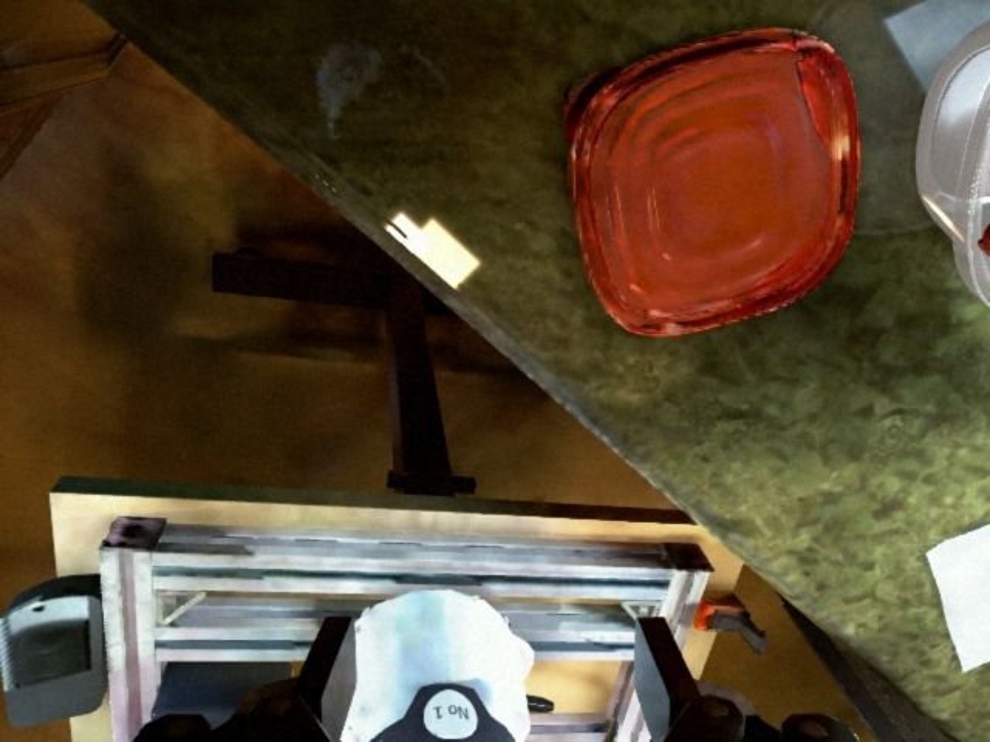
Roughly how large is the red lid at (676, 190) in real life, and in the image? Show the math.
Physical size ~ 16.6 cm
Opposite edges: (572, 216), (858, 145)
Size in the image = sqrt((858 - 572)**2 + (216 - 145)**2) = 295 px
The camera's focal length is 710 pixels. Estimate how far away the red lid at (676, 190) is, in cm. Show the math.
Distance from the camera = focal length * physical size / size in the image = 710 * 16.6 / 295 = 40.0 cm
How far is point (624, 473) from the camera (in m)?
1.641
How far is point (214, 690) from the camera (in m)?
0.606
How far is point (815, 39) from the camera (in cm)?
36.1
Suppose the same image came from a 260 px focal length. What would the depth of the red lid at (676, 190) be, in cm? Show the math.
Distance from the camera = focal length * physical size / size in the image = 260 * 16.6 / 295 = 14.6 cm
